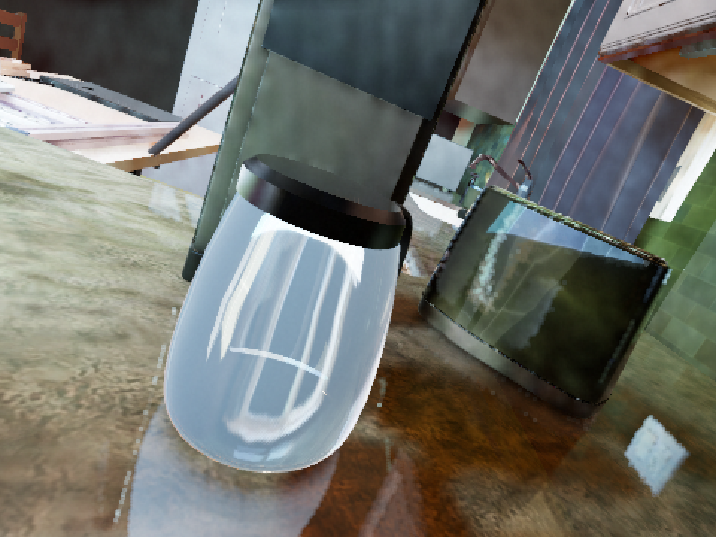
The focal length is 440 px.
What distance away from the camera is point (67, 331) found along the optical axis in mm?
305

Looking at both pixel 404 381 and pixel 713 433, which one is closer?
pixel 404 381

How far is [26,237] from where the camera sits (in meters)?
0.399

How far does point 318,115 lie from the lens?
1.298 feet

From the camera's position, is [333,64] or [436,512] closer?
[436,512]

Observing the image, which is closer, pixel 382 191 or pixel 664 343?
pixel 382 191

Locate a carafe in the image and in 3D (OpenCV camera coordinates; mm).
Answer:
(281,360), at (-38, 46, 222)

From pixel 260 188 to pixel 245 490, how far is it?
0.526 ft

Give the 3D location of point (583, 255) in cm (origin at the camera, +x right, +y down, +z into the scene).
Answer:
(23.7, -1.4, 45.3)

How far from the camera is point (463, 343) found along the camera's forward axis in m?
0.521

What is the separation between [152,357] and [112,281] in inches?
4.36

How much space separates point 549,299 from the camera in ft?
1.538

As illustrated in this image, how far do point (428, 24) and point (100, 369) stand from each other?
36.8cm

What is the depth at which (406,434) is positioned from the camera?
33.4cm

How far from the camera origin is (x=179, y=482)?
0.754ft

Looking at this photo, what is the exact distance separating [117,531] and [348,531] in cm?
11.1

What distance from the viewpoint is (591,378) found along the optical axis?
1.476ft

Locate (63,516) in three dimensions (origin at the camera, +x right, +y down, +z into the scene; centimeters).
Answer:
(-12.7, 10.7, 19.5)

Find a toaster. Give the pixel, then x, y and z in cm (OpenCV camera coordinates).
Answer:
(578, 318), at (23.1, 5.2, 45.3)
